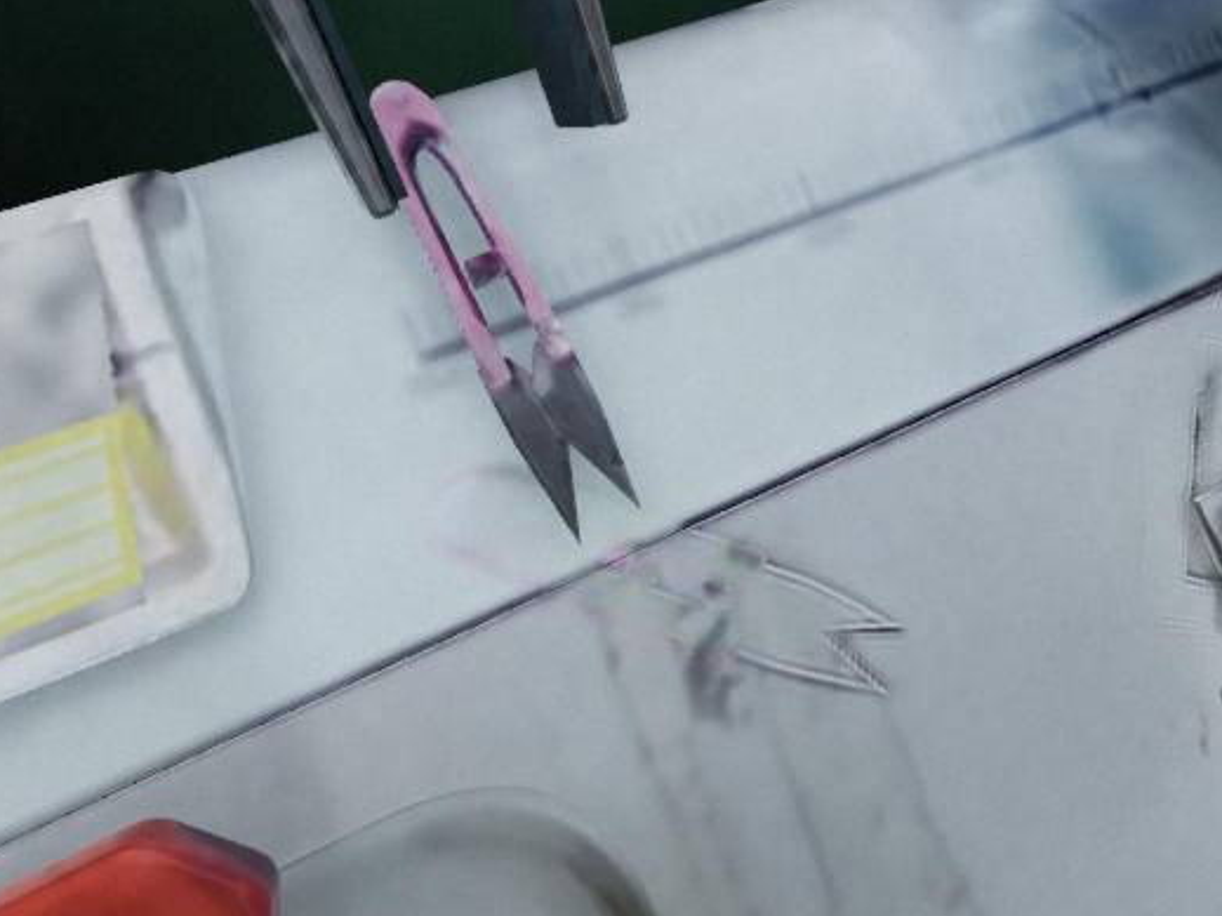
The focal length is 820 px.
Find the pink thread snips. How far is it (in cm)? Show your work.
Location: (566, 406)
Edges: (379, 85), (569, 446)
Apparent span = sqrt((569 - 379)^2 + (446 - 85)^2) = 408 px
Physical span ≈ 8.8 cm
Distance from the camera = focal length * physical span / apparent span = 820 * 8.8 / 408 = 17.7 cm
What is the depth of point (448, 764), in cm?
16.8
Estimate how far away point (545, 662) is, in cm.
17.5
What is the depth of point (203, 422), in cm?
16.0
